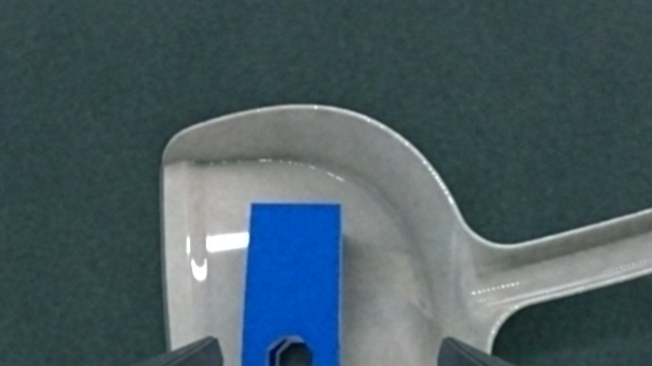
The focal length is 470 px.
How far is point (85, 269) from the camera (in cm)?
26.4
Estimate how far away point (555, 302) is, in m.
0.257
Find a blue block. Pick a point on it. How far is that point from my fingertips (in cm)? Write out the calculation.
Where the fingertips would meet: pixel (329, 350), depth ≈ 12.8 cm
Blue block: pixel (299, 285), depth ≈ 21.4 cm
Ahead = object depth − fingertip depth = 21.4 − 12.8 = 8.6 cm
Right of the fingertips ≈ -1.6 cm
Down from the fingertips ≈ -0.3 cm
Distance = √(ahead² + right² + down²) = √(8.6² + (-1.6)² + (-0.3)²) = 8.8 cm
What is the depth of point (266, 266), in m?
0.218
